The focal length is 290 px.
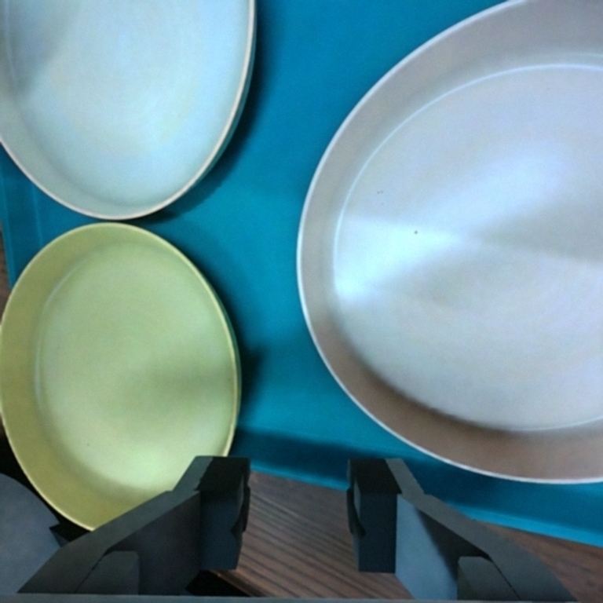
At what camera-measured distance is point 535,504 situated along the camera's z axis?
5.35 inches

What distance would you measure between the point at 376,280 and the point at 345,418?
8.0 cm

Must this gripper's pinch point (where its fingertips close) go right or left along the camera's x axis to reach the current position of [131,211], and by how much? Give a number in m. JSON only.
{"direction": "left", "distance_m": 0.100}

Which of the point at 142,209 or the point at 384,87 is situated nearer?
the point at 384,87

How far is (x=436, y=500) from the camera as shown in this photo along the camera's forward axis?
6.2 centimetres

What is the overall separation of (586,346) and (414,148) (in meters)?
0.12

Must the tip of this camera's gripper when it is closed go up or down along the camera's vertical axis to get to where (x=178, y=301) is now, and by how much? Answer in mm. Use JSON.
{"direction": "up", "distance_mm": 51}

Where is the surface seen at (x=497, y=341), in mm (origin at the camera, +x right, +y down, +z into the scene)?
(91, 19, 136)

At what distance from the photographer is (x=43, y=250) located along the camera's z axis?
0.19 metres

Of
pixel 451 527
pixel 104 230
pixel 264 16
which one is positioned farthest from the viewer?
pixel 104 230

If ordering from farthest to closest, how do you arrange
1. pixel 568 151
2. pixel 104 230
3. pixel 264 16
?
pixel 104 230
pixel 264 16
pixel 568 151

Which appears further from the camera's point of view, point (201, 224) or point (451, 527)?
point (201, 224)

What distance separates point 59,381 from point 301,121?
0.777 ft

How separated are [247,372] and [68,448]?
147mm

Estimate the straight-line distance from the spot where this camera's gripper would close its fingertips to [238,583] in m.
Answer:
0.20

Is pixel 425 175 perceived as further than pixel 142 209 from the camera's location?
No

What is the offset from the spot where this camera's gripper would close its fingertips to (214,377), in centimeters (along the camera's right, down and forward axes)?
(-5.1, -0.6, 9.1)

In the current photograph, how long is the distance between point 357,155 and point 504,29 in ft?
0.22

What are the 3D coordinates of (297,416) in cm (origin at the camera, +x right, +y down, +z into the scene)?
(-0.2, 6.9, 17.5)

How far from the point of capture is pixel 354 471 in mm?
75

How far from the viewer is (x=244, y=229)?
0.17 meters

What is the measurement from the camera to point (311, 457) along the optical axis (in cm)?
16.8

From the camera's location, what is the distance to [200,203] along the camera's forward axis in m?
0.17

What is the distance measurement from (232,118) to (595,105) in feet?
0.49

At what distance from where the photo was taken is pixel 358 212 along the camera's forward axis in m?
0.15

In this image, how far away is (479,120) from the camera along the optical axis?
127 mm

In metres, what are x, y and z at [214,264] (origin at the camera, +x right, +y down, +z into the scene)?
(-0.053, -0.022, 0.178)
